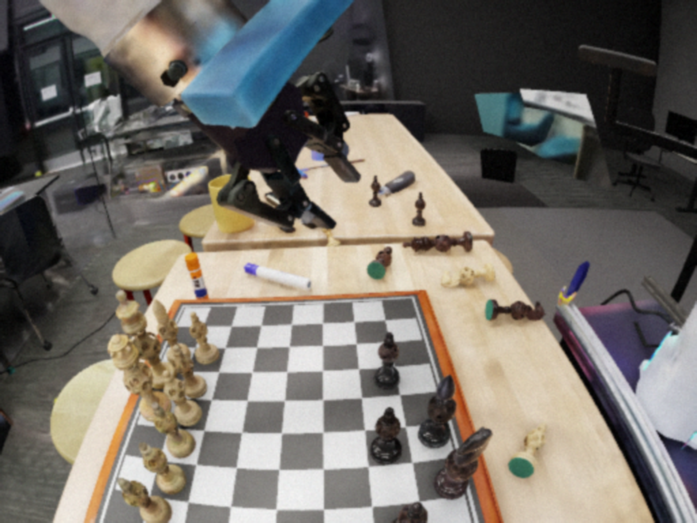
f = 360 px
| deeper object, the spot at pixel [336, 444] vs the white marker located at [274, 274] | The white marker located at [274, 274] |
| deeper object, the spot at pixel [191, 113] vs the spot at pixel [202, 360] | The spot at pixel [202, 360] |
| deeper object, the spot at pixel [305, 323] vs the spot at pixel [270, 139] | The spot at pixel [305, 323] |
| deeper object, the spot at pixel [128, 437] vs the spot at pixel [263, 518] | The spot at pixel [128, 437] |
